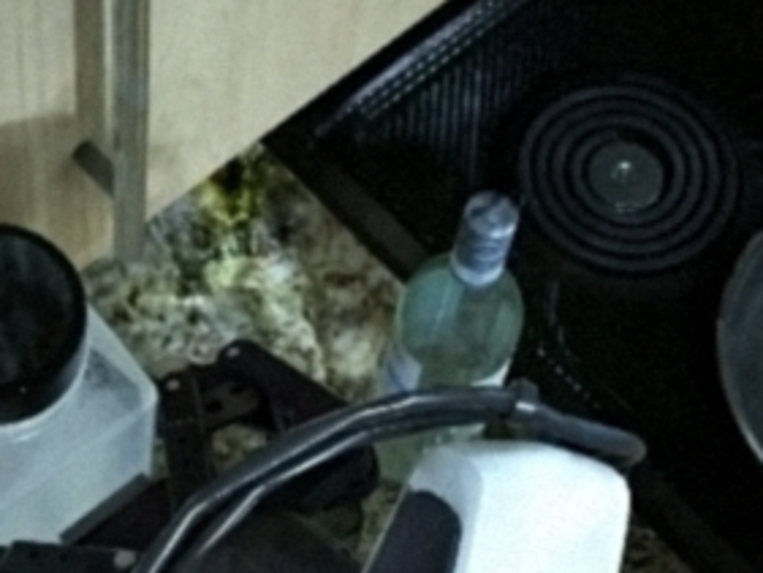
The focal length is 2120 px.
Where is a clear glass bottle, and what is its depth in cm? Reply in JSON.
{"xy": [468, 324], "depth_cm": 123.7}
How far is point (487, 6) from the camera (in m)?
1.51
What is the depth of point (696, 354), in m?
1.42
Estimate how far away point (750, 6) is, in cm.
152.1
